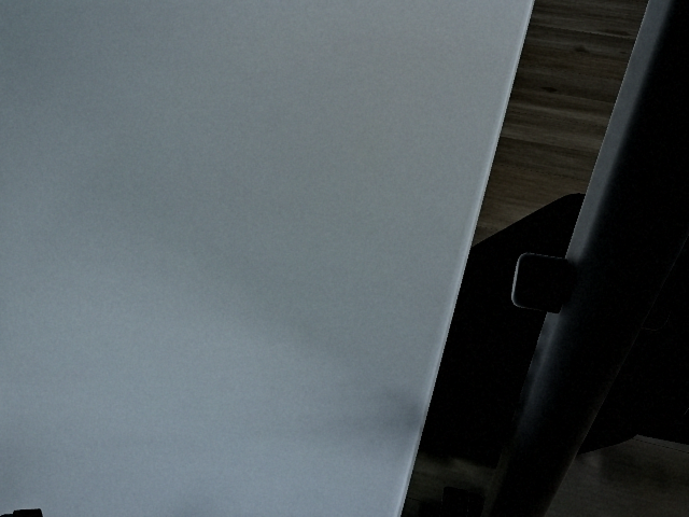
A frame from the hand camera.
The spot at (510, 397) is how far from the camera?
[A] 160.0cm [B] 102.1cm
[B] 102.1cm
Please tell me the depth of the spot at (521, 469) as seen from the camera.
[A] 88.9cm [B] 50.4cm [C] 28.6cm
[C] 28.6cm
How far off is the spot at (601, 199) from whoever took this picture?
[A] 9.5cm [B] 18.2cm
[B] 18.2cm
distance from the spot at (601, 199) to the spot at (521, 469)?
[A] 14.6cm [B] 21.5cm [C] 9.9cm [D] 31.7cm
[A] 14.6cm
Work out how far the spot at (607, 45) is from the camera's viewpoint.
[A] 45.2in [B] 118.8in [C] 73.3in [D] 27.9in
[C] 73.3in
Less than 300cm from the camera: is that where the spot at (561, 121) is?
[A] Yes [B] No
[A] Yes
